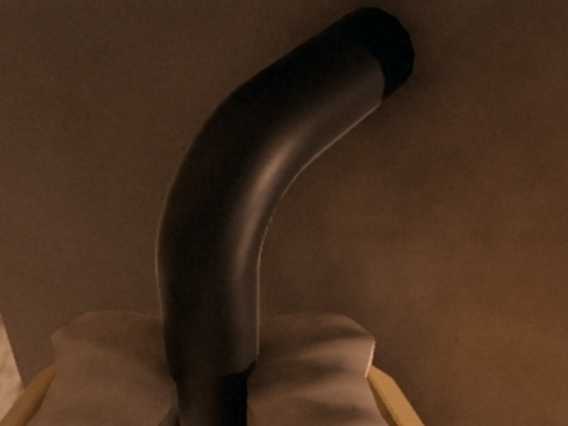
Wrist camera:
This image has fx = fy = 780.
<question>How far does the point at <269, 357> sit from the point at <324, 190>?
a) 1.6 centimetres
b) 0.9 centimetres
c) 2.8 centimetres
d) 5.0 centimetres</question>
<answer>c) 2.8 centimetres</answer>
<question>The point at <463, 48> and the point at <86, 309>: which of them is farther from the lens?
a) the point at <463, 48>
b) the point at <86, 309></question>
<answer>b) the point at <86, 309></answer>
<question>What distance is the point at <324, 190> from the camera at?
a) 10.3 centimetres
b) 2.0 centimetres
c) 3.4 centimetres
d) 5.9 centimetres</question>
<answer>a) 10.3 centimetres</answer>
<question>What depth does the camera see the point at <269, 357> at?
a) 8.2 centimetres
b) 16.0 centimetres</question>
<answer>a) 8.2 centimetres</answer>
